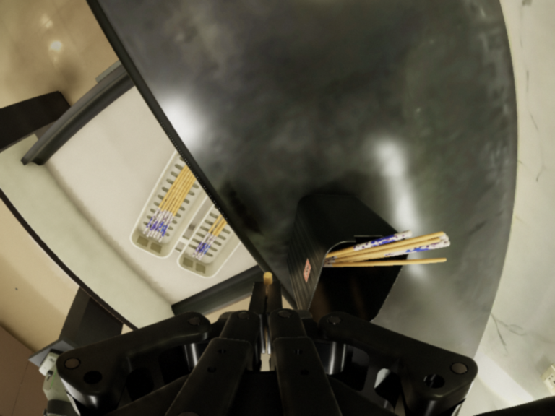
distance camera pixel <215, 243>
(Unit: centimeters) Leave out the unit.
61.2
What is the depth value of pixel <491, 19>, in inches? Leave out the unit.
11.1
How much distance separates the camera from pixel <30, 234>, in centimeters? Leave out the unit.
36.2
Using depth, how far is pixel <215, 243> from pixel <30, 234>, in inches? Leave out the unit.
15.7
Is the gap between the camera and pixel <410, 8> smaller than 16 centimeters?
Nope.
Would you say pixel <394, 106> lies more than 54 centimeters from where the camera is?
Nope.
